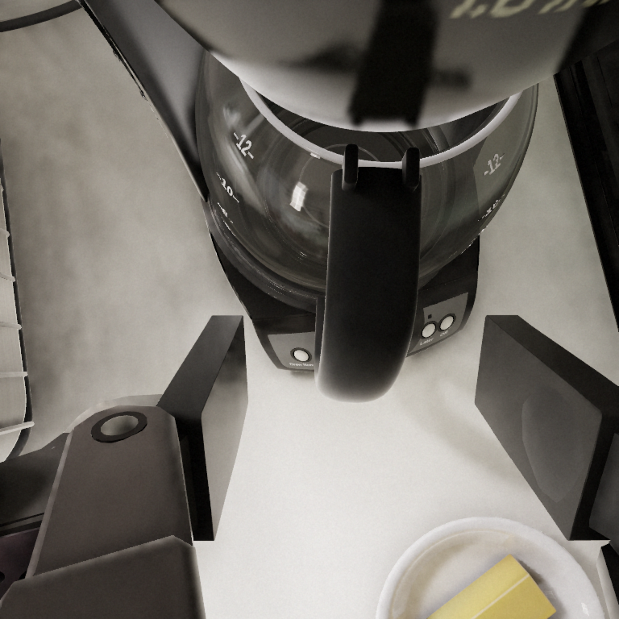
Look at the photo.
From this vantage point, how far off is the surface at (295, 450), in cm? Approx. 30.3 cm.
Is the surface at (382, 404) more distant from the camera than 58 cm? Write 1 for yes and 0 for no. 0
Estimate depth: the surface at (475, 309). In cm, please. Approx. 31.0 cm.
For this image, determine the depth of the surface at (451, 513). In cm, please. Approx. 29.6 cm.
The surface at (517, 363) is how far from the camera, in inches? Approx. 3.0 in.
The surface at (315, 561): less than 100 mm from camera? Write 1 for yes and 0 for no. 0
